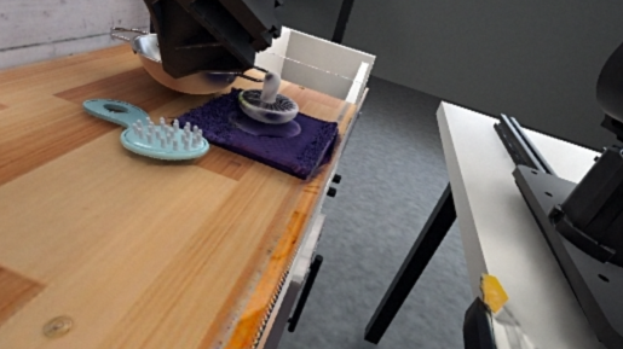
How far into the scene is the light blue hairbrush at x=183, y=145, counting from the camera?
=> 8.6 inches
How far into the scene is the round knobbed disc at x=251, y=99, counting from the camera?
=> 10.9 inches
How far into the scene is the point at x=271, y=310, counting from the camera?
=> 4.7 inches
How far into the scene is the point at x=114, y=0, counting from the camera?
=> 13.7 inches
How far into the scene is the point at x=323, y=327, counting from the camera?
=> 30.9 inches
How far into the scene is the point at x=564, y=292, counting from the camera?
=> 9.5 inches
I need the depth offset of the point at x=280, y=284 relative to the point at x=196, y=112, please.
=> -5.4 inches
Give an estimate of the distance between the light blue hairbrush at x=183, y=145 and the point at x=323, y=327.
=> 26.5 inches
